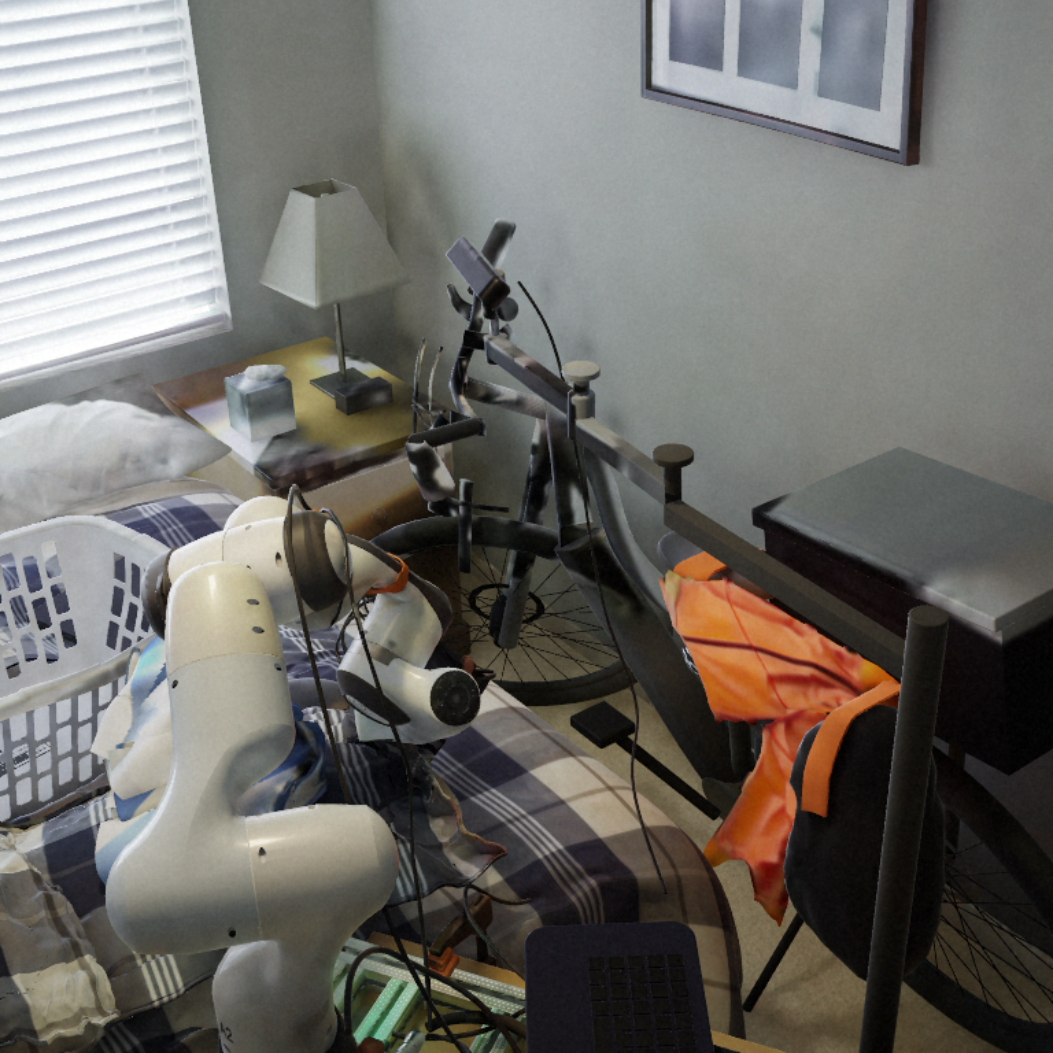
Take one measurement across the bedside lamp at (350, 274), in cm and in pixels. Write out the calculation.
True span ≈ 24.1 cm
Endpoints: (297, 301), (394, 252)
Span in pixels = √((394 − 297)² + (301 − 252)²) = 109 px
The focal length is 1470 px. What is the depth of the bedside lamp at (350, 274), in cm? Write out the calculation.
Distance = focal length × true span / span in pixels = 1470 × 24.1 / 109 = 325.0 cm
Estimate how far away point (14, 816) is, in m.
2.088
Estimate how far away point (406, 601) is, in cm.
183.4
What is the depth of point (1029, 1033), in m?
2.341
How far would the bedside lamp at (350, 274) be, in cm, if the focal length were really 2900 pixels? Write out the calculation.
Distance = focal length × true span / span in pixels = 2900 × 24.1 / 109 = 641.2 cm
